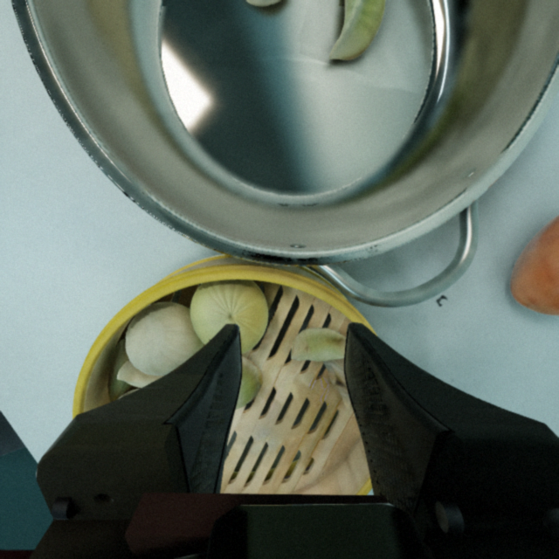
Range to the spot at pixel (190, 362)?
approximately 3.4 inches
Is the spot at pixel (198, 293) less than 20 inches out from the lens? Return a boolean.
true
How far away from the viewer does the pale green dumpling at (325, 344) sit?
approximately 8.3 inches
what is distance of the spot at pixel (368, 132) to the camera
approximately 8.6 inches
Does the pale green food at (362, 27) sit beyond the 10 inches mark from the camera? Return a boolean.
false
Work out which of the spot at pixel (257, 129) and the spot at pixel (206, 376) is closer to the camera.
the spot at pixel (206, 376)
